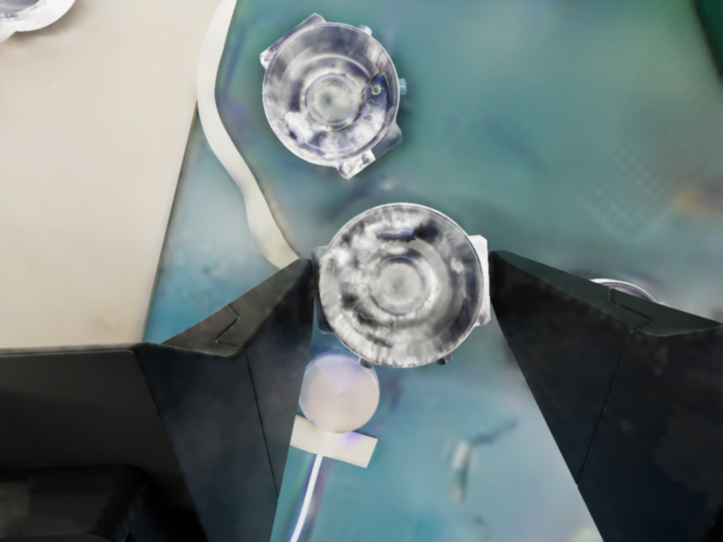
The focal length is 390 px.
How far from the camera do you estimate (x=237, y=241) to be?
0.143m

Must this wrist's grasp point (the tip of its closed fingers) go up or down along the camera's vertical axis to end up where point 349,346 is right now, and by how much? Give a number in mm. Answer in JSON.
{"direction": "down", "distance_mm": 20}

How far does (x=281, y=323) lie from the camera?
76 mm

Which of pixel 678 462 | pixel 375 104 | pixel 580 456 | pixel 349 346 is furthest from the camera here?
pixel 375 104

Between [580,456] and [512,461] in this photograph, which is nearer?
[580,456]

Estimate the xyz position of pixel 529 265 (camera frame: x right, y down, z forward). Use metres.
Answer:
(0.039, -0.001, 0.092)

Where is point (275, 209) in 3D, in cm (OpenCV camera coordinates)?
(-3.1, -2.2, 14.2)

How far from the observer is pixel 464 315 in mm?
109

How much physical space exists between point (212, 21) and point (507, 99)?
10.6cm

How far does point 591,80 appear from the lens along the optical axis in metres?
0.138

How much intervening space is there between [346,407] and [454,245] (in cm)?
7.1

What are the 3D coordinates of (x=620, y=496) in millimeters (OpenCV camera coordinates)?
(43, 38, 65)

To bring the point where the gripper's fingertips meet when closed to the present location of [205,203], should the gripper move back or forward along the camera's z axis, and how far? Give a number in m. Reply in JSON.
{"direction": "forward", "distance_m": 0.031}

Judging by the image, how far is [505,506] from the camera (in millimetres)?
151

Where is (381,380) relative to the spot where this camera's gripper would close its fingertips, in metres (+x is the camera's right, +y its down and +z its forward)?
(-0.001, 0.041, 0.036)

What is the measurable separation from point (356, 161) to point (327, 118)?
0.066ft

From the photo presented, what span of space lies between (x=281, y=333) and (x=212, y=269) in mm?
79

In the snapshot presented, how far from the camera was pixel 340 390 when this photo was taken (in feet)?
0.459

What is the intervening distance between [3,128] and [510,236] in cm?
18.4

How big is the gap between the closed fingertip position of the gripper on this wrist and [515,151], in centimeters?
7.0

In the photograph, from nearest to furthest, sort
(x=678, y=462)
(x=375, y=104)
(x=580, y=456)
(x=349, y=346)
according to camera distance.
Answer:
(x=678, y=462), (x=580, y=456), (x=349, y=346), (x=375, y=104)

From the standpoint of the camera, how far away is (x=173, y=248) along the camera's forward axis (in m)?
0.143

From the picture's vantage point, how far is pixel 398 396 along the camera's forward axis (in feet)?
0.484

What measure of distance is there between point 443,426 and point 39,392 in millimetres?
136

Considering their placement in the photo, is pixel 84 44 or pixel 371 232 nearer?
pixel 371 232

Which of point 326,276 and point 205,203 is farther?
point 205,203

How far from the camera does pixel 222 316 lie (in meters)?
0.070
